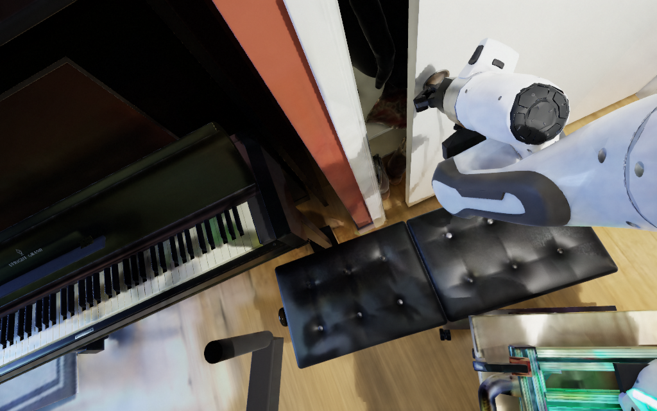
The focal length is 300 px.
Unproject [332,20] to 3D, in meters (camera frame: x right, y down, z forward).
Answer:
(0.005, -0.252, 0.411)

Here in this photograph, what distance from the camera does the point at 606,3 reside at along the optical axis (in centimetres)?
64.4

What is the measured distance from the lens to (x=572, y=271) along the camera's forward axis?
0.873 m

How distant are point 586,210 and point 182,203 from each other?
84.3 cm

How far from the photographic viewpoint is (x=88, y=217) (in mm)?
821

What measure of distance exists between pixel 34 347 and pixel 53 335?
0.232ft

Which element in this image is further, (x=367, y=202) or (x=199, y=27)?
(x=367, y=202)

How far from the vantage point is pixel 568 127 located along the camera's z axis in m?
1.451

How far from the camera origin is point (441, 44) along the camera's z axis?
56.3 cm

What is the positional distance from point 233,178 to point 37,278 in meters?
0.627

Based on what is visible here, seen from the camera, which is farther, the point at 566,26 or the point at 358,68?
the point at 358,68

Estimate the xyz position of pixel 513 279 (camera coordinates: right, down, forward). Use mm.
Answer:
(557, 223, 904)

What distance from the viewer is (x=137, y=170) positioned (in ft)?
2.405

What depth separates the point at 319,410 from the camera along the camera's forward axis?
1357 mm

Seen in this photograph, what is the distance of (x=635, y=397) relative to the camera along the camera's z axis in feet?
1.746

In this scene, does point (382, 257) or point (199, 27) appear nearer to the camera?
point (199, 27)

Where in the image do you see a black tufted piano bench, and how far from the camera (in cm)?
[439,246], 98.0 cm

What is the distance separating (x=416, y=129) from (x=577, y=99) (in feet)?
2.407
